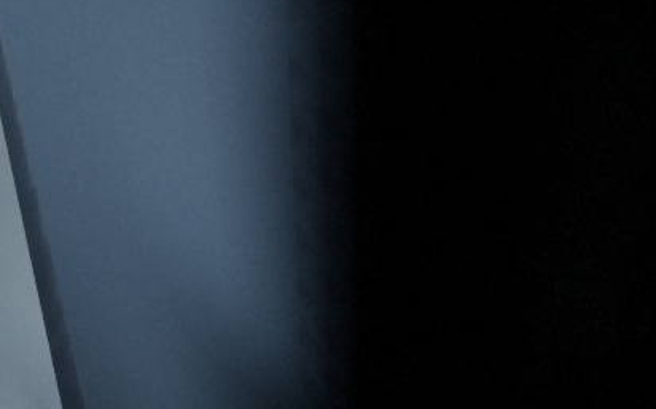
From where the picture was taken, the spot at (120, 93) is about 6 feet away.
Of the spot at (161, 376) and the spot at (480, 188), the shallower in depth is the spot at (480, 188).
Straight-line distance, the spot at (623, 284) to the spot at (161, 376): 4 feet.
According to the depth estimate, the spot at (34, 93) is 7 feet from the camera.
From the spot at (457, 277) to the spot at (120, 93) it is 2 feet.
